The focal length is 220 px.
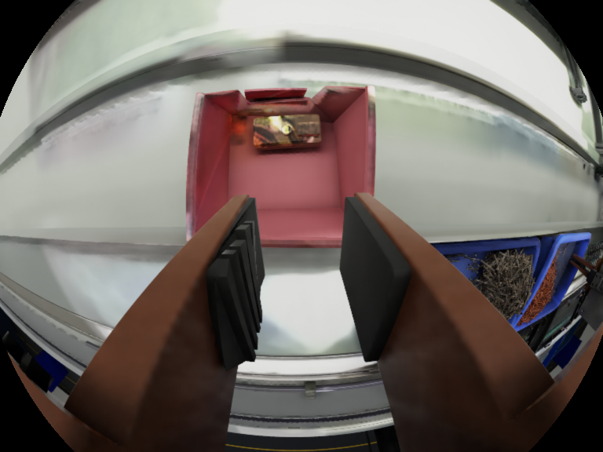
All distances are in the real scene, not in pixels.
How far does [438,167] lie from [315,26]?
278 mm

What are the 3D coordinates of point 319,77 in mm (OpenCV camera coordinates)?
(25, -212, 264)

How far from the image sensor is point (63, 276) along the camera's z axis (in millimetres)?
209

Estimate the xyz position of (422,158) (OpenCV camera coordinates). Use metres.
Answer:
(0.187, -0.104, 0.295)

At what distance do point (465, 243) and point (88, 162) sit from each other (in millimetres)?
604

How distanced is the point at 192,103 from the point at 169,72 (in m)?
0.067

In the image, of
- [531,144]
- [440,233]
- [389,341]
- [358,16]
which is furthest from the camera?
[531,144]

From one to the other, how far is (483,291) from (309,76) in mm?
372

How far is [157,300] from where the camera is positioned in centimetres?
2.2

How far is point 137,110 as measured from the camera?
263mm

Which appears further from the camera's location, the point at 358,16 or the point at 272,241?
the point at 358,16

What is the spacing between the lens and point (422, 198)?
1.018 ft

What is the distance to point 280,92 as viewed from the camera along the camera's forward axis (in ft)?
0.566

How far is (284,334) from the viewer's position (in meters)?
0.226

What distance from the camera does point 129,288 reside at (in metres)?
0.211

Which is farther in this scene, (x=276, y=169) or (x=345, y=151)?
(x=276, y=169)

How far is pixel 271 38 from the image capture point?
0.208m

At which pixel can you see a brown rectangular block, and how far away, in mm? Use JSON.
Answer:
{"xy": [264, 127], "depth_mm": 180}
